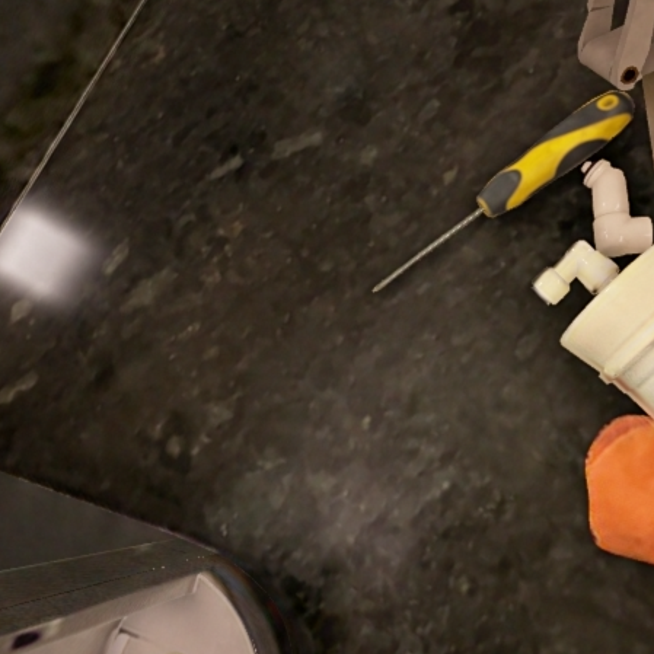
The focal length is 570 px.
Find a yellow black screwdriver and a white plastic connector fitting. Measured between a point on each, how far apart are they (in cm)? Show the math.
Yellow black screwdriver: at (581, 144), depth: about 27.3 cm
White plastic connector fitting: at (608, 217), depth: about 26.5 cm
Offset in the image plane: about 3.8 cm
Depth offset = 27.3 - 26.5 = 0.8 cm
Total distance = sqrt(offset in the image plane^2 + depth offset^2) = sqrt(3.8^2 + 0.8^2) = 3.9 cm
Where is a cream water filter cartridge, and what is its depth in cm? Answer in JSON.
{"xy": [651, 324], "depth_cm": 20.8}
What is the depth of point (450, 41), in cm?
33.0
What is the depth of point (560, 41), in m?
0.31
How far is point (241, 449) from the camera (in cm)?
30.1
